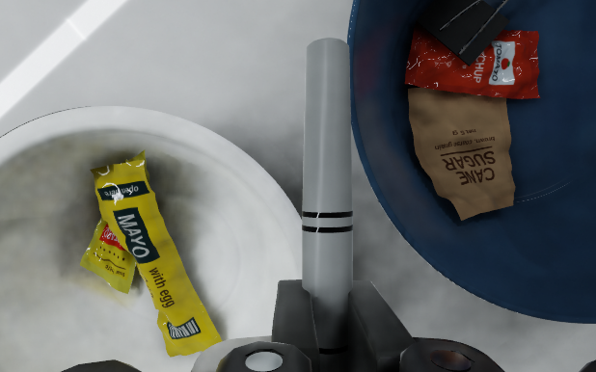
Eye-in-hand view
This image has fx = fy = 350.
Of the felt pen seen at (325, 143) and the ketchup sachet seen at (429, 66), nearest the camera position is the felt pen.
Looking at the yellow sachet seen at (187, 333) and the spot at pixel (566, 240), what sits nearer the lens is the spot at pixel (566, 240).
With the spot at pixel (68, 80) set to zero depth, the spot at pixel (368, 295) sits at -0.096 meters.
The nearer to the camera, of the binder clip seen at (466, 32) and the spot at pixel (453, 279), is the spot at pixel (453, 279).
